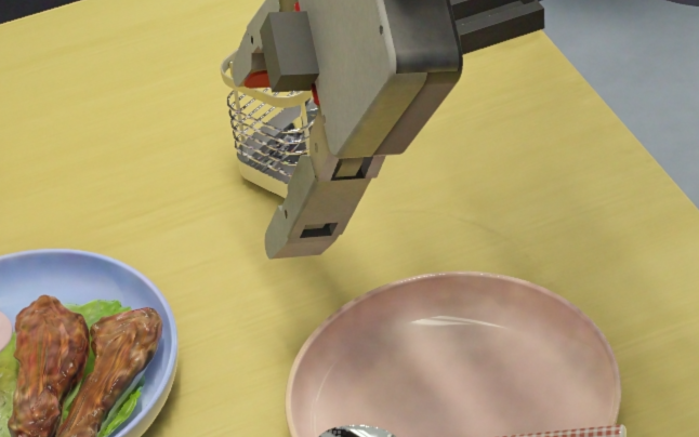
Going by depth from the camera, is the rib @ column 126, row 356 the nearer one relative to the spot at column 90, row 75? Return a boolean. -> True
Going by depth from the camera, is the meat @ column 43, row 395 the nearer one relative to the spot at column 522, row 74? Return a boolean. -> True
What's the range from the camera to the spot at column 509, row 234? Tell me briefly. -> Roughly 46.2 in.
